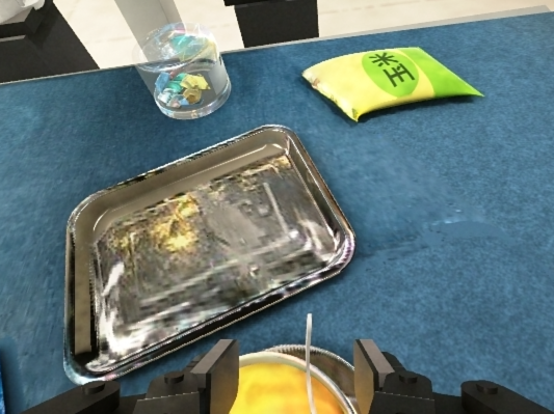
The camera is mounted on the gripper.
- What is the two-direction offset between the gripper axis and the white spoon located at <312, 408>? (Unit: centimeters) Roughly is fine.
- 1 cm right, then 4 cm down.
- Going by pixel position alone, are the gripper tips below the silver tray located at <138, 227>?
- Yes.
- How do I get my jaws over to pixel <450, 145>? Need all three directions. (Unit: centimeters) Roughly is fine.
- 16 cm right, then 15 cm up, then 22 cm forward.
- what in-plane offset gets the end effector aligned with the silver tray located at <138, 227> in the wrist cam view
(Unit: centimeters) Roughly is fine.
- 17 cm left, then 6 cm up.
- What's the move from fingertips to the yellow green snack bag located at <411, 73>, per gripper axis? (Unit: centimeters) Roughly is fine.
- 13 cm right, then 24 cm up, then 23 cm forward.
